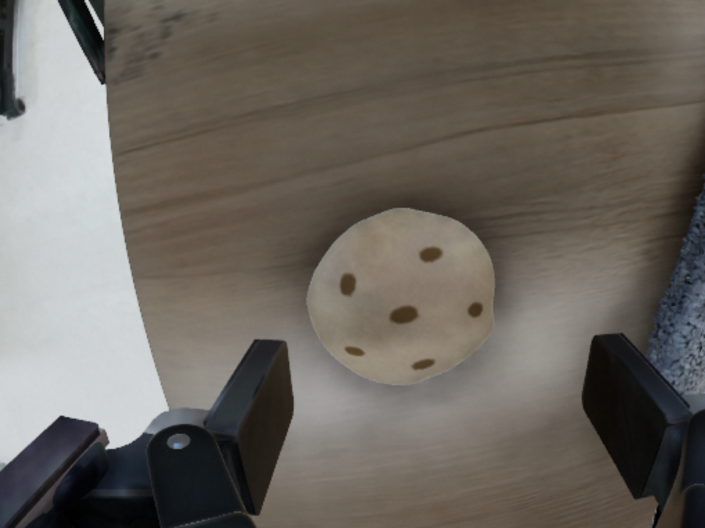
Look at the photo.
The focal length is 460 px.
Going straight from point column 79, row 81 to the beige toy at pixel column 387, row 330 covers 106.1 centimetres.
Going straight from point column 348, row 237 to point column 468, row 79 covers 6.8 centimetres.
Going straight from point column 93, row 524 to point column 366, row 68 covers 14.4 centimetres.
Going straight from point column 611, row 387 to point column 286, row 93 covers 13.0 centimetres.
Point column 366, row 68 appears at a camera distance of 14.3 centimetres.
